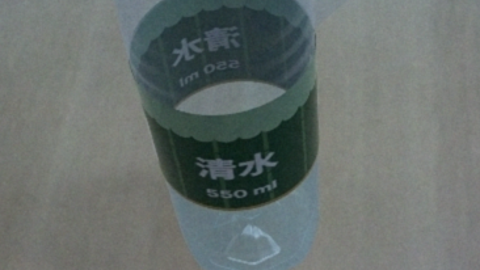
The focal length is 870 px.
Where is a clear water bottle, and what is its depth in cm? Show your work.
Position in the image: (259, 172)
Opposite edges: (140, 102), (317, 89)
Size in pixels = sqrt((317 - 140)^2 + (102 - 89)^2) = 177 px
True size: about 6.1 cm
Depth = focal length * true size / size in pixels = 870 * 6.1 / 177 = 30.0 cm
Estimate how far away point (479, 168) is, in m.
0.403
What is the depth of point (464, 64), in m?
0.442
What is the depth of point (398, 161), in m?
0.409
